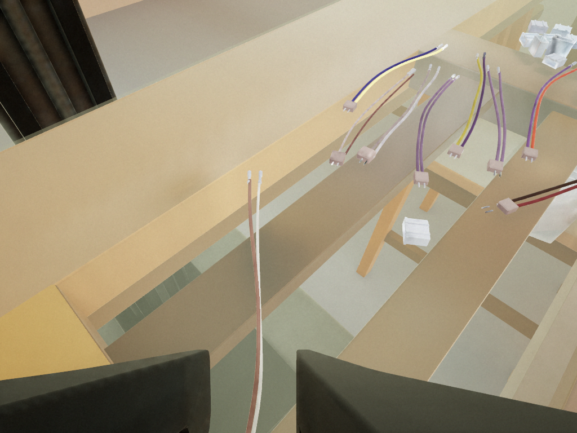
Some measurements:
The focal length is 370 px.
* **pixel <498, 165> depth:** 15.6 cm
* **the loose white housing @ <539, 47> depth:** 21.7 cm
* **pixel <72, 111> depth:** 34.2 cm
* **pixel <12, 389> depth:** 2.7 cm
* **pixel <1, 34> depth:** 28.7 cm
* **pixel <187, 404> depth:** 5.4 cm
